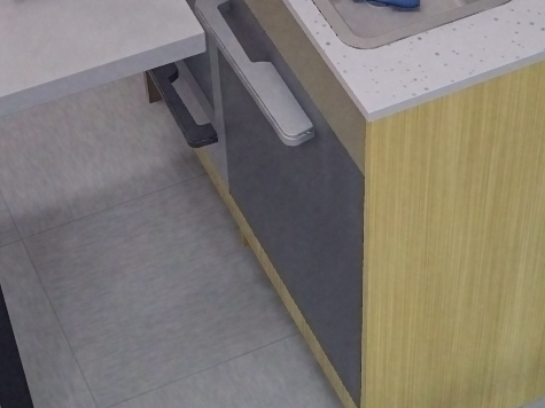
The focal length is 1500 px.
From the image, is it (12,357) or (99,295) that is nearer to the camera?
(12,357)

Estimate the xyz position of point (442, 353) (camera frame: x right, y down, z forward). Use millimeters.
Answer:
(187, 165, 1659)

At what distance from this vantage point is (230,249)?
2.004m

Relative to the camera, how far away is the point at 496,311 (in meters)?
1.646

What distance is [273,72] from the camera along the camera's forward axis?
5.061ft

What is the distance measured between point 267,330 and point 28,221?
0.381m

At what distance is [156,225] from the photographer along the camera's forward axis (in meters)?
2.036

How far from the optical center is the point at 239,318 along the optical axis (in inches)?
75.92

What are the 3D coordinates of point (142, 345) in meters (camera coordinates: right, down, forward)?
(-0.165, 0.180, 1.905)

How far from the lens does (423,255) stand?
150.9 centimetres

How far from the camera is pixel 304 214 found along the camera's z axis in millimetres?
1632

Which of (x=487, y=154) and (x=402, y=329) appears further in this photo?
(x=402, y=329)

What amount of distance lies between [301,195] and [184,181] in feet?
1.620

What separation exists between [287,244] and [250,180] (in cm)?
10.4

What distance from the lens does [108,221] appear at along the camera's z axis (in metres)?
2.043

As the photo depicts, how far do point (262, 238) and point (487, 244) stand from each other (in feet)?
1.251

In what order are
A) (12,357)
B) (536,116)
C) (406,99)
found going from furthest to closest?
(12,357) → (536,116) → (406,99)
